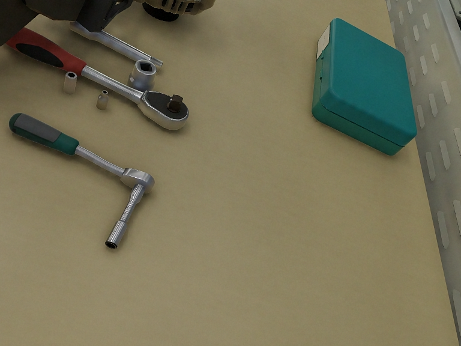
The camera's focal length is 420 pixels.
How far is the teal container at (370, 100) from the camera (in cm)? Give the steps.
True size ~ 18.4 cm
Opposite edges: (315, 63), (414, 112)
Apparent size = sqrt((414 - 315)**2 + (112 - 63)**2) = 110 px
Depth = focal length * true size / apparent size = 420 * 18.4 / 110 = 70.3 cm
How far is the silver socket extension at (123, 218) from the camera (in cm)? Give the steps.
True size ~ 7.0 cm
Opposite edges: (109, 247), (141, 185)
Apparent size = sqrt((141 - 109)**2 + (247 - 185)**2) = 70 px
Depth = focal length * true size / apparent size = 420 * 7.0 / 70 = 42.0 cm
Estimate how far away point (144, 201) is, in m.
0.443
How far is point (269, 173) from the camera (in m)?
0.545
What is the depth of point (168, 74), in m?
0.578
